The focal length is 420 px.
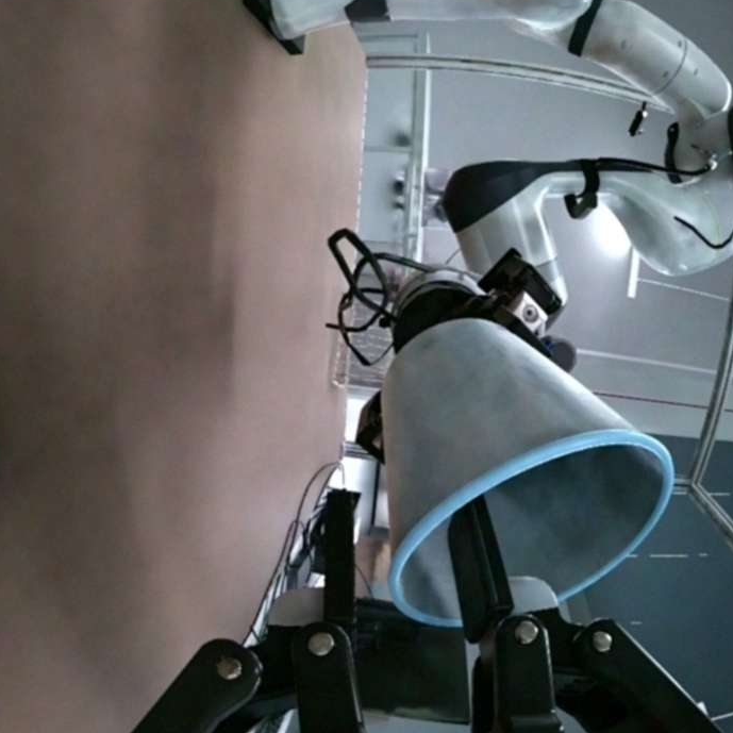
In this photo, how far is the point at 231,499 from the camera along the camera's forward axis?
537 mm

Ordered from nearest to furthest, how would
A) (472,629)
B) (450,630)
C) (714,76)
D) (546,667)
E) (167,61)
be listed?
1. (546,667)
2. (472,629)
3. (167,61)
4. (714,76)
5. (450,630)

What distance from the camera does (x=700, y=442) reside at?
106.5 cm

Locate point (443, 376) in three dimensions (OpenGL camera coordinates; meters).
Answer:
(0.024, -0.003, -0.130)

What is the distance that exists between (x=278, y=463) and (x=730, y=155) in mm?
829

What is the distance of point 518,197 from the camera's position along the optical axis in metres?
0.350

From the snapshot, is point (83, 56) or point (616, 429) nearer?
point (616, 429)

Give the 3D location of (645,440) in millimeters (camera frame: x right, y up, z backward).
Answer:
(68, -18, -87)

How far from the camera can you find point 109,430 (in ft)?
0.969

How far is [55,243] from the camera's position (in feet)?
0.719

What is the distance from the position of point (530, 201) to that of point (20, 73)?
0.413 metres

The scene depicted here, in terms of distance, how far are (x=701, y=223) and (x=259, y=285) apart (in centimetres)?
56.3

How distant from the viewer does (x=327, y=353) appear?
971 mm

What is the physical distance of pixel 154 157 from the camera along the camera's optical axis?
0.302m

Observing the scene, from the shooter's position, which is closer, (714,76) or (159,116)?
(159,116)

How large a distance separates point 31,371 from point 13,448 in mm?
51

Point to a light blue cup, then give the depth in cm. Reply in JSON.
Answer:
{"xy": [447, 405], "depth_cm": 11.7}

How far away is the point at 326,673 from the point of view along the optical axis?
0.065m
